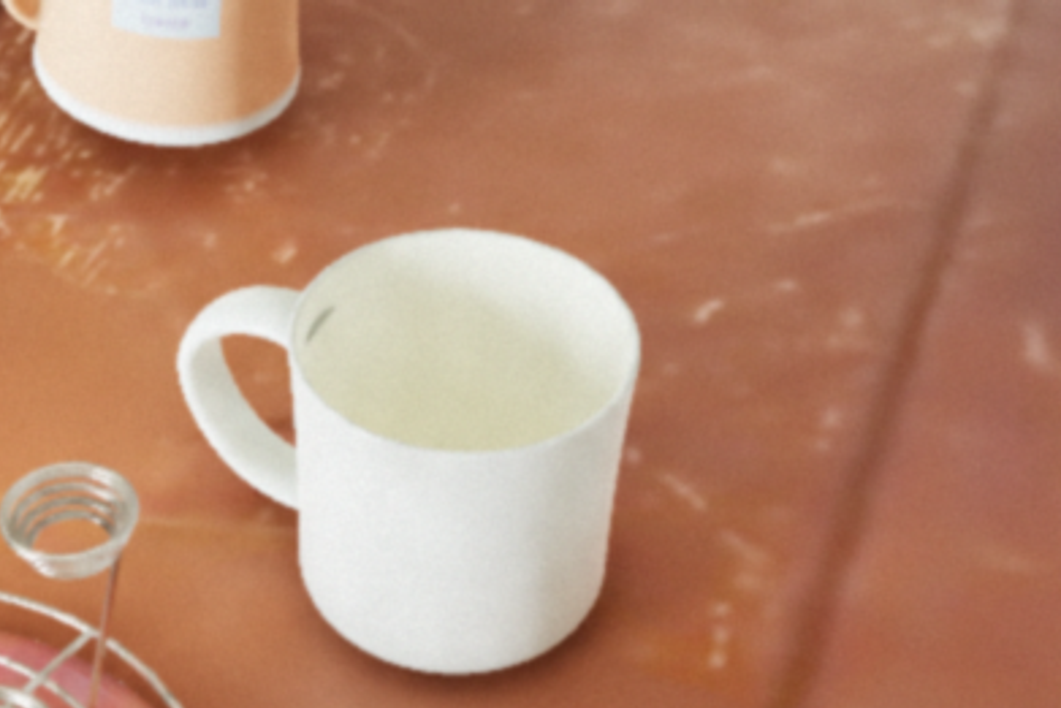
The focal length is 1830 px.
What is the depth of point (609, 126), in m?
0.700
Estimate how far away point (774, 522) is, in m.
0.551
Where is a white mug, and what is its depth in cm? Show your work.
Pixel: (416, 511)
Endpoints: (370, 244), (516, 664)
Size in pixels = sqrt((516 - 370)^2 + (664 - 244)^2) = 445 px
Actual size: about 12.1 cm
Distance = focal length * actual size / size in pixels = 1830 * 12.1 / 445 = 49.8 cm
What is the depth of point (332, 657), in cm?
51.2
